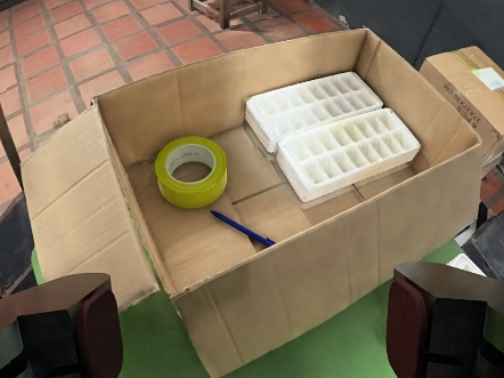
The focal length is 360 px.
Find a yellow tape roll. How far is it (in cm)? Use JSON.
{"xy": [210, 189], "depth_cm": 52.5}
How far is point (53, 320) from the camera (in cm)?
7.9
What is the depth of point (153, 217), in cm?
54.2
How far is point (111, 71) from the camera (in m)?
1.693
